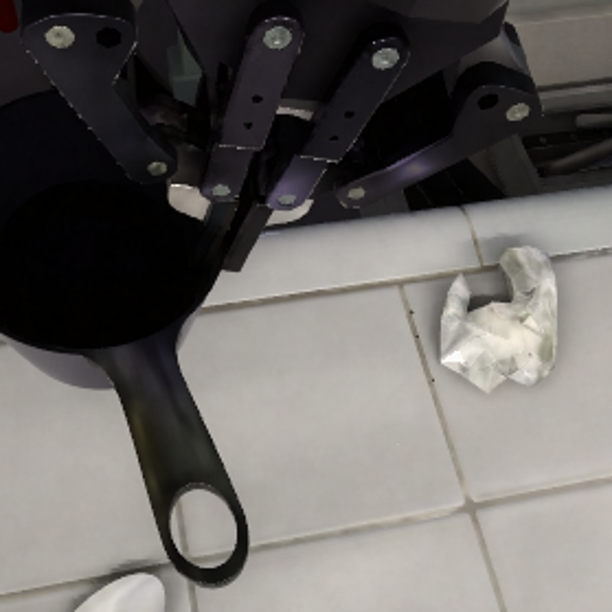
[INFO] farther of the black pan-shaped container at (95, 266) and the point at (389, 62): the black pan-shaped container at (95, 266)
[INFO] the point at (536, 141) distance to camera: 66.4 centimetres
[INFO] farther from viewpoint the point at (277, 141) vs the point at (161, 200): the point at (161, 200)
[INFO] the point at (459, 18) observed depth: 16.2 centimetres
